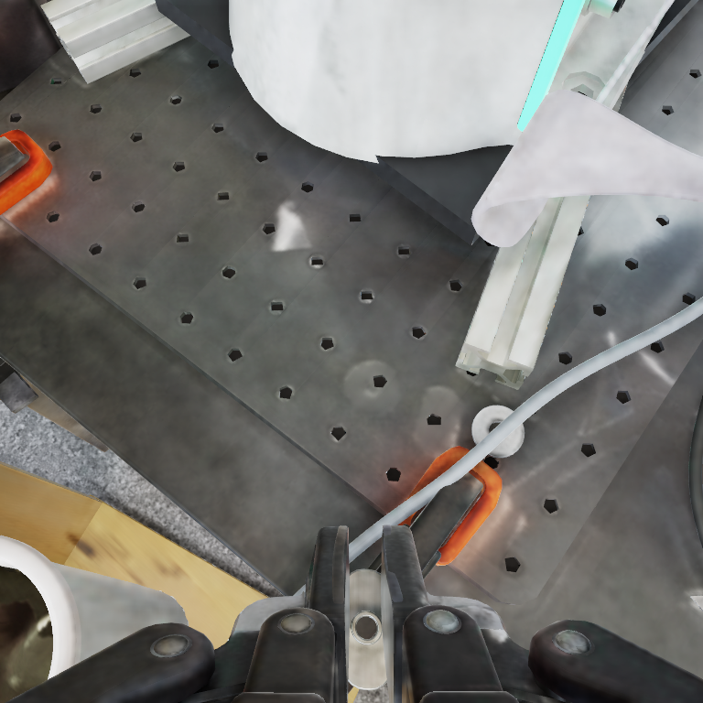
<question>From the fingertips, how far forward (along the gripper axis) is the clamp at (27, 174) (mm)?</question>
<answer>144 mm</answer>
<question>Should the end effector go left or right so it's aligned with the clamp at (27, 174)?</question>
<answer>Left</answer>
